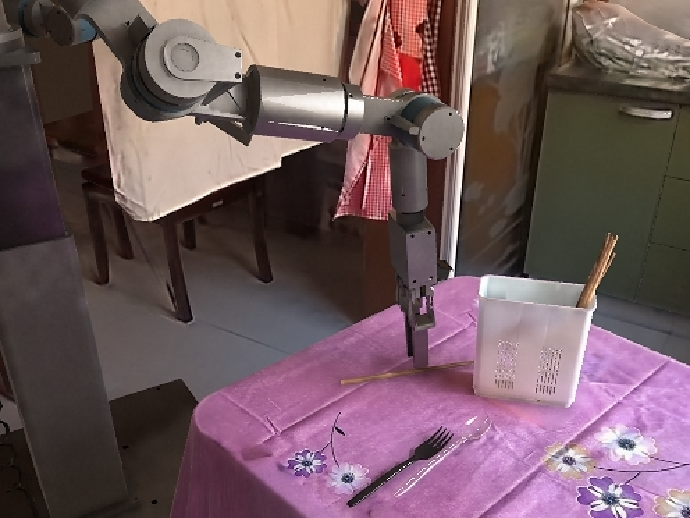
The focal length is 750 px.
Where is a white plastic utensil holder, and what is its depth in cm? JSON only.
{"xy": [548, 316], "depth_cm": 96.4}
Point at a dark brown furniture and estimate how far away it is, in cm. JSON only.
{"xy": [262, 252], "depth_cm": 284.7}
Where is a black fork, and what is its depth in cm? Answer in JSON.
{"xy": [366, 492], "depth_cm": 88.7}
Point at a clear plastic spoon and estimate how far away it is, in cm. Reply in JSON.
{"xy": [484, 422], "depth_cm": 99.9}
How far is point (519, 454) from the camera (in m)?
0.951
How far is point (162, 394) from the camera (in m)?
1.743
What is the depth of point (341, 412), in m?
1.026
